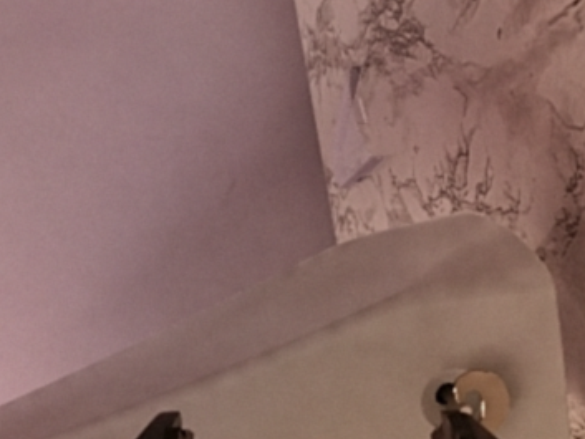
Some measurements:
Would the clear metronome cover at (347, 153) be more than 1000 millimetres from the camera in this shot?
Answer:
No.
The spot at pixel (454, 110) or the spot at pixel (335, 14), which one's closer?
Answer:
The spot at pixel (454, 110).
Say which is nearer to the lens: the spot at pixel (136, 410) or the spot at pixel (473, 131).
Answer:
The spot at pixel (136, 410).
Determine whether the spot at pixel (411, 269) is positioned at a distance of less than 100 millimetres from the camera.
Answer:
No.
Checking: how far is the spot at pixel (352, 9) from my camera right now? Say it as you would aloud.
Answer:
Five hundred twenty-seven millimetres.
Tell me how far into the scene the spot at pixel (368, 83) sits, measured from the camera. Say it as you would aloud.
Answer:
Five hundred nineteen millimetres.
